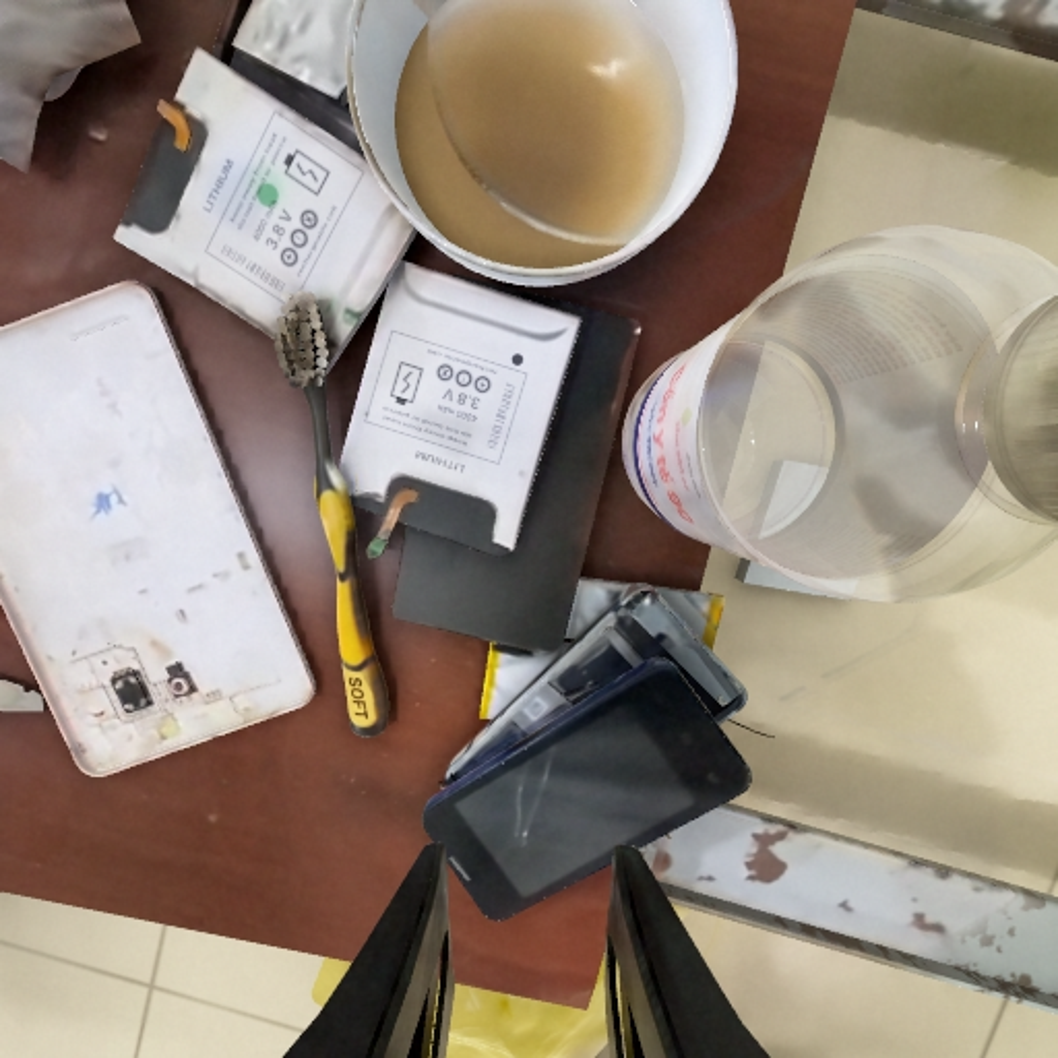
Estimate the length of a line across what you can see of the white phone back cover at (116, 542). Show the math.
True span ~ 18.3 cm
Endpoints: (24, 318), (199, 743)
Span in pixels = sqrt((199 - 24)**2 + (743 - 318)**2) = 460 px
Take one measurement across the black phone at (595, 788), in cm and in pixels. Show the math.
True span ~ 11.7 cm
Endpoints: (457, 877), (712, 714)
Span in pixels = sqrt((712 - 457)**2 + (877 - 714)**2) = 303 px
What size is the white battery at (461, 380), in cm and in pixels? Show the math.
True span ~ 9.6 cm
Endpoints: (417, 528), (489, 287)
Span in pixels = sqrt((489 - 417)**2 + (528 - 287)**2) = 252 px
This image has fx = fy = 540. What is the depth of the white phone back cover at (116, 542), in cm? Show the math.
Distance from the camera = focal length * true span / span in pixels = 540 * 18.3 / 460 = 21.5 cm
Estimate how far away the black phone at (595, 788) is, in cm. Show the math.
Distance from the camera = focal length * true span / span in pixels = 540 * 11.7 / 303 = 20.9 cm
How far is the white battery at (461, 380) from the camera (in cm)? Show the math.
Distance from the camera = focal length * true span / span in pixels = 540 * 9.6 / 252 = 20.6 cm
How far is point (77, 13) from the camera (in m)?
0.169
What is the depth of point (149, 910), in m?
0.238
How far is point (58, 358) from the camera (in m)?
0.212
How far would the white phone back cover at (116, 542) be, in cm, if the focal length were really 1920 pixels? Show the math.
Distance from the camera = focal length * true span / span in pixels = 1920 * 18.3 / 460 = 76.4 cm
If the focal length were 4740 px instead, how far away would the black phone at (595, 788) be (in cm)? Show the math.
Distance from the camera = focal length * true span / span in pixels = 4740 * 11.7 / 303 = 183.0 cm
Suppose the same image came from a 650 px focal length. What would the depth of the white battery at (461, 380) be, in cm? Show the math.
Distance from the camera = focal length * true span / span in pixels = 650 * 9.6 / 252 = 24.8 cm
